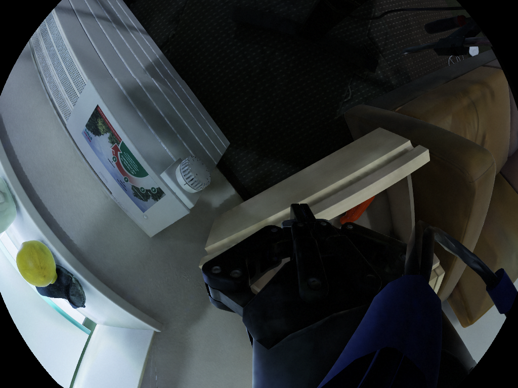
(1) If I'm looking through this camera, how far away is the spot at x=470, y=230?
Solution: 214 mm.
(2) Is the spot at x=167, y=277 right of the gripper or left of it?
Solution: Left.
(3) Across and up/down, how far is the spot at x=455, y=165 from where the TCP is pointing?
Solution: 308 mm right, then 51 mm up.
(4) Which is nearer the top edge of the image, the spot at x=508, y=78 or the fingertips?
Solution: The spot at x=508, y=78.
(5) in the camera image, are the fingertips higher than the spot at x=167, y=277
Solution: Yes.
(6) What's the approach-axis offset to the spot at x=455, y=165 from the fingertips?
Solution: 59 mm.
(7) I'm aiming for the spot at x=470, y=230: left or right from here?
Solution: Right.
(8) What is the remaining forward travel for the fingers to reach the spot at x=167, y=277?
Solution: 97 mm.
